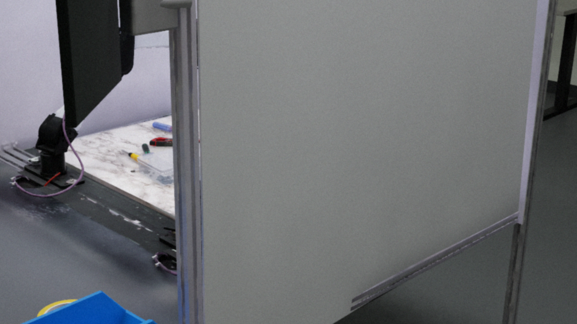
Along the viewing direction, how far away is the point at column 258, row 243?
1.42 m
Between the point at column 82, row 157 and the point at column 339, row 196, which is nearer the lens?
The point at column 339, row 196
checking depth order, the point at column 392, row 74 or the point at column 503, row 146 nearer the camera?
The point at column 392, row 74
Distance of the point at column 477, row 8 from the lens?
1.75 m
